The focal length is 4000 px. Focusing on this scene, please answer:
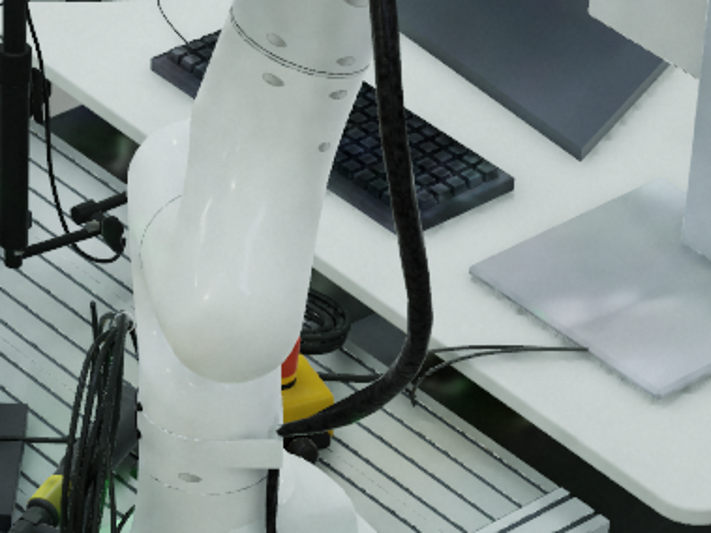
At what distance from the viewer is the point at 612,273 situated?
3501mm

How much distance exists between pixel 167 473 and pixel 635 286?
576 mm

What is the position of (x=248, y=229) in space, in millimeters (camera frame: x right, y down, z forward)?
(-78, -27, 2911)

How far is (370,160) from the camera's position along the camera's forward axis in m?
3.61

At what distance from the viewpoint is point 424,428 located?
11.265ft

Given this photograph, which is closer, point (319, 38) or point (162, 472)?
point (319, 38)

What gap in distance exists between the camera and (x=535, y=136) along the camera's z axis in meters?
3.70

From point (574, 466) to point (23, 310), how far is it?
638 millimetres

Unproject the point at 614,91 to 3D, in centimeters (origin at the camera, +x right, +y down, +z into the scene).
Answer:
(24.2, -16.4, 374.4)

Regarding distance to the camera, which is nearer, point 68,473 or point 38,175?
point 68,473

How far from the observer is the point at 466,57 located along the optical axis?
148.89 inches

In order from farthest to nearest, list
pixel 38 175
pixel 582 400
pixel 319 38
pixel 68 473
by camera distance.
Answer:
pixel 38 175
pixel 582 400
pixel 68 473
pixel 319 38

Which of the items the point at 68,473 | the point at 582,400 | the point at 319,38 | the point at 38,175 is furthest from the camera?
the point at 38,175

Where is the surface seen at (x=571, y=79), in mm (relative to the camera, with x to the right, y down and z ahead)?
(202, -175, 3757)

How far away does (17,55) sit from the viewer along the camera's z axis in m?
3.37

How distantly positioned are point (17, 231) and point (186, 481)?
45.9 centimetres

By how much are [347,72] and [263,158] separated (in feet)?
0.29

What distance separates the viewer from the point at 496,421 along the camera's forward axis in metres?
3.96

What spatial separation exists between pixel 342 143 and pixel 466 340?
0.950ft

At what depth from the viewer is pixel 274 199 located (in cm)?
291.6

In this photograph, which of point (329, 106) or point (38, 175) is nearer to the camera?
point (329, 106)

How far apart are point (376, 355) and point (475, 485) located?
681 mm

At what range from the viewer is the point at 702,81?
11.283 feet
